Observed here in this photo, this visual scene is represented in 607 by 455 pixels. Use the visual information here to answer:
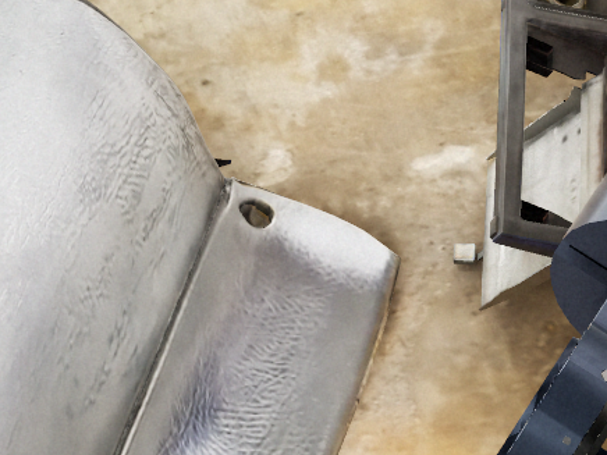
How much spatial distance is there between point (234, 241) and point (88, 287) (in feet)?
0.42

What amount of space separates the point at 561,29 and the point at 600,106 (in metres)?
0.05

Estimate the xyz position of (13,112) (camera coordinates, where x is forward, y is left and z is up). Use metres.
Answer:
(1.552, 0.148, 0.059)

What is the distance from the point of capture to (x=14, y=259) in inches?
59.45

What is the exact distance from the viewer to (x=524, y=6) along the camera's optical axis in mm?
1658

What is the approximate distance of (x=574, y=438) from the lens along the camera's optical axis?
3.451ft

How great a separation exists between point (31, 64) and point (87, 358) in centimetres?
15.7

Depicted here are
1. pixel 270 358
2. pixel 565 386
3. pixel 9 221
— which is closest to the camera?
pixel 565 386

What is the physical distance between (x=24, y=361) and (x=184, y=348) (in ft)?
0.41

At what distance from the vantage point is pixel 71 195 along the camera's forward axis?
1.55m

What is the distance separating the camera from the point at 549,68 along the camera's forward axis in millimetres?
1650

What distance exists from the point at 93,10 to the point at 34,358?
0.20 m

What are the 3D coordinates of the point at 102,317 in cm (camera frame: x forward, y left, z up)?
(154.9, 10.2, -4.6)

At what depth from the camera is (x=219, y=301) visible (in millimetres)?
1630

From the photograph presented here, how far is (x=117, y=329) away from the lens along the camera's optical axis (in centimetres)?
155.8

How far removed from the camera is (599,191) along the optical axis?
1150mm

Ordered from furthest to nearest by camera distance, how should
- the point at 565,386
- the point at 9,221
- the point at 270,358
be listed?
the point at 270,358, the point at 9,221, the point at 565,386

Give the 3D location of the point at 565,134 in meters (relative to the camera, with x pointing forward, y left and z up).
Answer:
(1.671, -0.144, 0.051)

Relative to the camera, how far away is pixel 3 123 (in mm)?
1546

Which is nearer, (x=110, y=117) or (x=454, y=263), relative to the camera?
(x=110, y=117)

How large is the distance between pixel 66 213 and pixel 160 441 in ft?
0.42

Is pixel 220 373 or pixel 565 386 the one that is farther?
pixel 220 373

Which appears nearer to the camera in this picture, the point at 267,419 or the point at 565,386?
the point at 565,386
